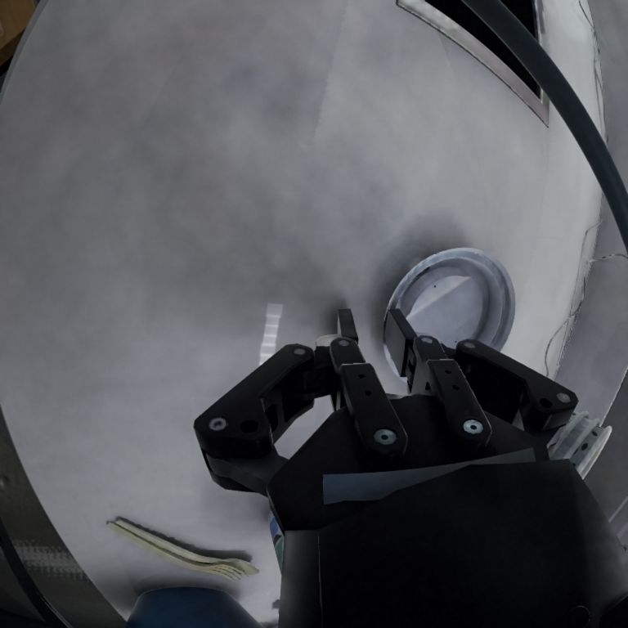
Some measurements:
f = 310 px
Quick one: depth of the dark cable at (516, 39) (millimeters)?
43 mm
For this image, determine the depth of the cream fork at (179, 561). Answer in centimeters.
18.0 cm
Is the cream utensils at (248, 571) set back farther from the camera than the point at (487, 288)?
yes
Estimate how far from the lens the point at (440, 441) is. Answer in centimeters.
7.6 cm
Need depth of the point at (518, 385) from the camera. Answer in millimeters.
96 mm
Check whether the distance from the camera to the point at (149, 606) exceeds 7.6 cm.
yes
